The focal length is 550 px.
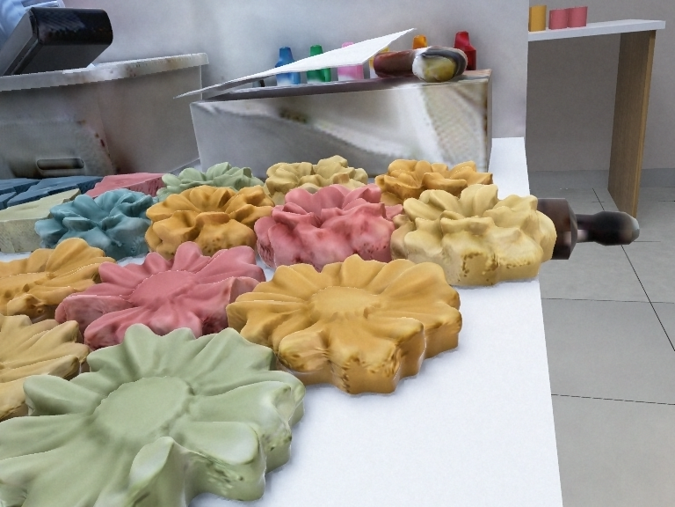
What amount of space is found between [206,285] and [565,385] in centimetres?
135.0

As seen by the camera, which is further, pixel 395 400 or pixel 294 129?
pixel 294 129

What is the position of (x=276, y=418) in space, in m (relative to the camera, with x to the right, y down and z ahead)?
(-0.011, 0.030, 0.102)

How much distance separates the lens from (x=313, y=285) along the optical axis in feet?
0.504

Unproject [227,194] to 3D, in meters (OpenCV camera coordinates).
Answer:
(-0.044, -0.024, 0.219)

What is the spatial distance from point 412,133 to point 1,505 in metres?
0.232

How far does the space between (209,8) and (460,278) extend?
30.7 cm

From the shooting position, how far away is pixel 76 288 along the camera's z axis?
0.172 m

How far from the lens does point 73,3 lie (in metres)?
0.408

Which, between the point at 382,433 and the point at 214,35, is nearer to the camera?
the point at 382,433

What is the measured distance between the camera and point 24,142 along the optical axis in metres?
0.309

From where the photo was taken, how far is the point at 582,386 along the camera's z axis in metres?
1.324

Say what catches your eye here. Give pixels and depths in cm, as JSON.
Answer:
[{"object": "orange daisy", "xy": [376, 339], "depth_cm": 12.3}, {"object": "yellow flower", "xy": [466, 254], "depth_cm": 15.8}, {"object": "white sheet", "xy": [344, 58], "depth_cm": 25.4}]

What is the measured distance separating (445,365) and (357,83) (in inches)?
8.93

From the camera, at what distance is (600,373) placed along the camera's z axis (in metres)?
1.364

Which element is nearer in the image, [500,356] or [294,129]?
[500,356]

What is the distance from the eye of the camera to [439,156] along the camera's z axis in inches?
10.97

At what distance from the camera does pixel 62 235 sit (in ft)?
0.696
